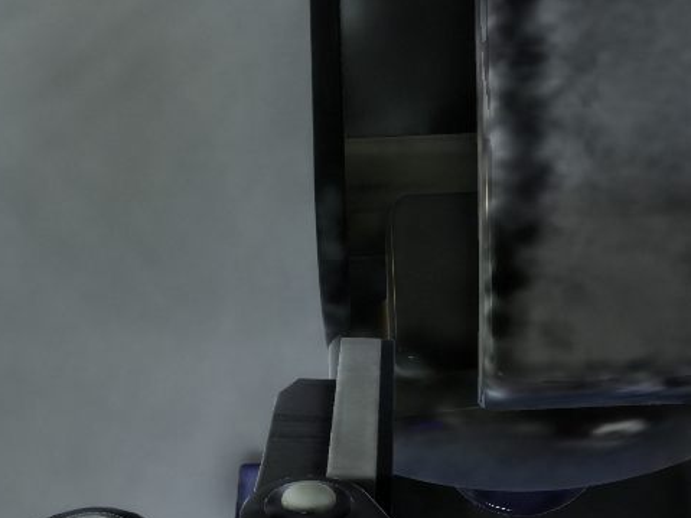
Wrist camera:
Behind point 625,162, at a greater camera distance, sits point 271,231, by 0.270 m.
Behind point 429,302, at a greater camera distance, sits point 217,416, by 0.236 m.
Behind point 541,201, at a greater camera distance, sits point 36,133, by 0.284 m.
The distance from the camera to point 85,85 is 0.454 m.
